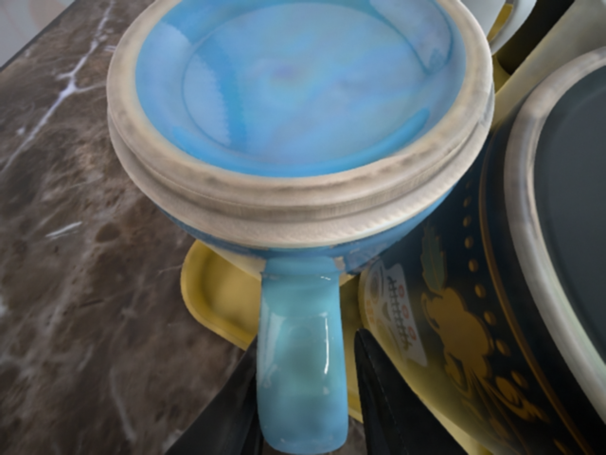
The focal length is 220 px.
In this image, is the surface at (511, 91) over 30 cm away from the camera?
nope

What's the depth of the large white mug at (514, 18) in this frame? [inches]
approximately 5.1 in

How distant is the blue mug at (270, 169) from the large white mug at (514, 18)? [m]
approximately 0.196 m

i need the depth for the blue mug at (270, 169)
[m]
approximately 0.037 m

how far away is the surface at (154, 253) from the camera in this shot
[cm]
approximately 15.4 cm

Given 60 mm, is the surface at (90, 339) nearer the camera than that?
nope

